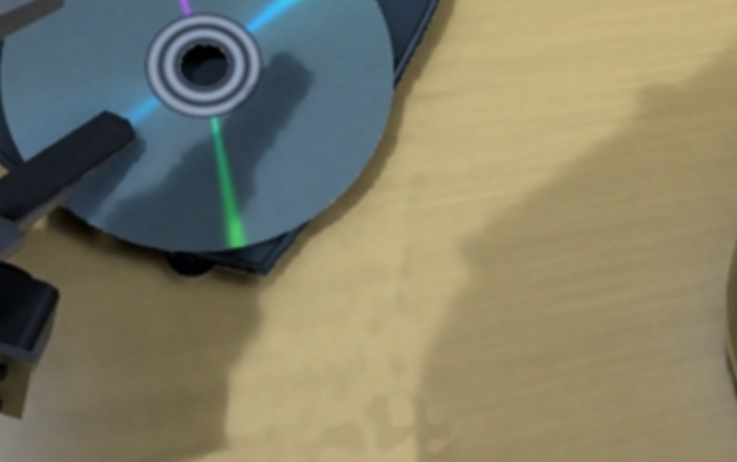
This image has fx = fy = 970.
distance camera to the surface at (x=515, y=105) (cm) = 34
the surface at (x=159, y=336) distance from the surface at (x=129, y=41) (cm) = 9
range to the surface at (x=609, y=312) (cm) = 32
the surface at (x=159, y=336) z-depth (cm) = 30
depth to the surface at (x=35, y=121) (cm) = 30
